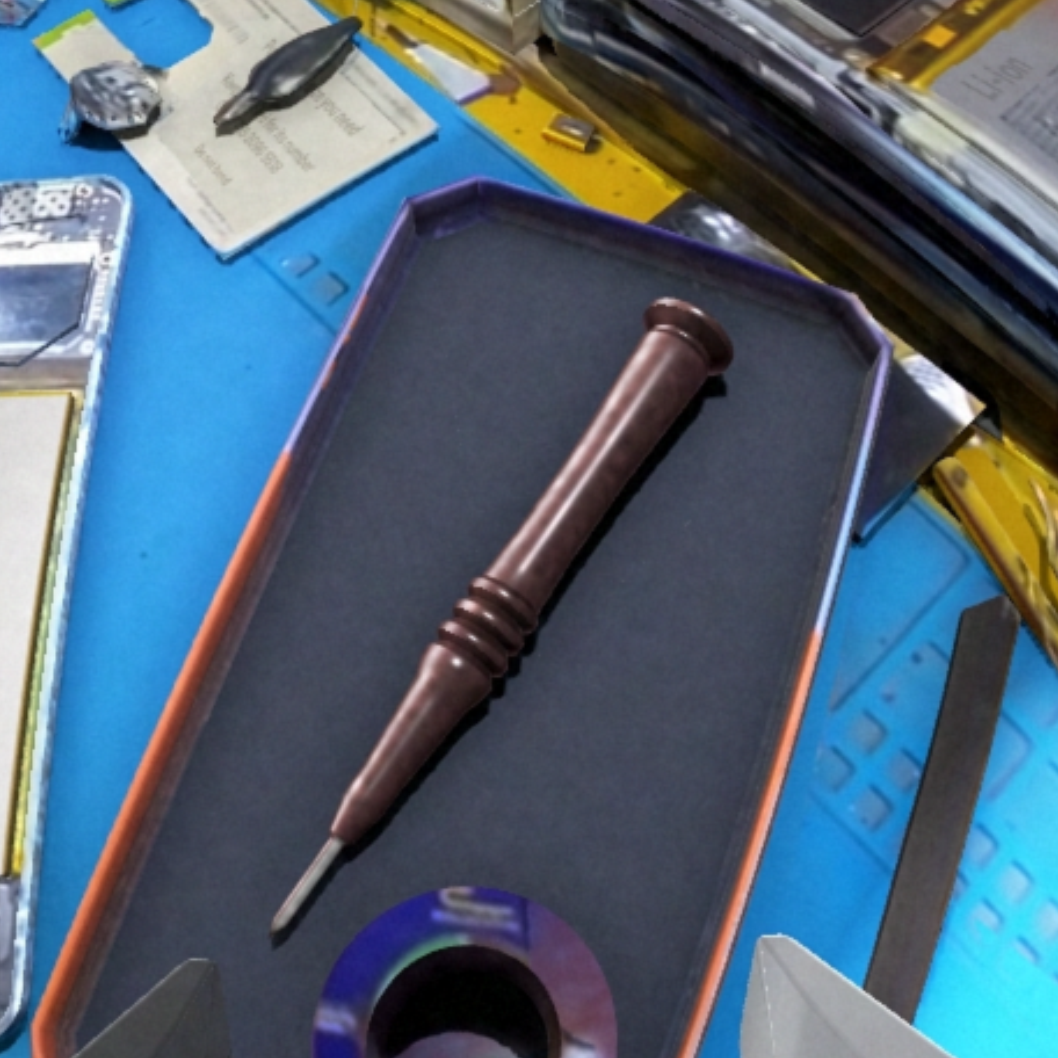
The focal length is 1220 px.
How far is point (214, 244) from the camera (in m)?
0.22
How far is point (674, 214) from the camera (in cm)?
22.1
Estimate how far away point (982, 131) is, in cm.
17.3
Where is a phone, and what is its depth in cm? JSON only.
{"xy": [998, 298], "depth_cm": 18.2}
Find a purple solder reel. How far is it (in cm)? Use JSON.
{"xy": [453, 1045], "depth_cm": 16.4}
